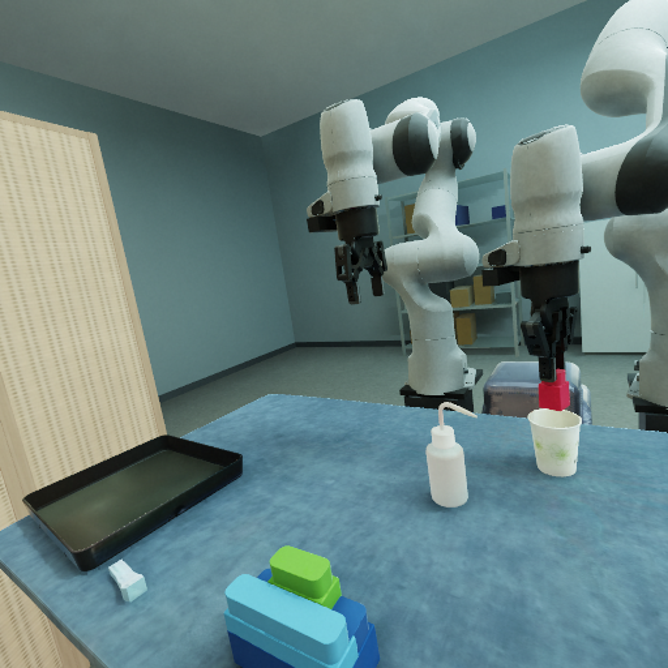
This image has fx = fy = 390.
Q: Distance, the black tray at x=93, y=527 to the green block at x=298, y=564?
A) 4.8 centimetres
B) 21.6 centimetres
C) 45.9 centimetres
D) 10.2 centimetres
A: C)
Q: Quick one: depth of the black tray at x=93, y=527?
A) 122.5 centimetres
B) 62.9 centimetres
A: B)
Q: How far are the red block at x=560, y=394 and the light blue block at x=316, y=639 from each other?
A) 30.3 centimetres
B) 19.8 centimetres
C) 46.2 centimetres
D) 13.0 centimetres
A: C)
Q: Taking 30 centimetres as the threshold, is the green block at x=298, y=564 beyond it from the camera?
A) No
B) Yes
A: B)
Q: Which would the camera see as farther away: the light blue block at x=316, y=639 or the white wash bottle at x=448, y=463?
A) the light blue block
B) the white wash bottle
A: B)
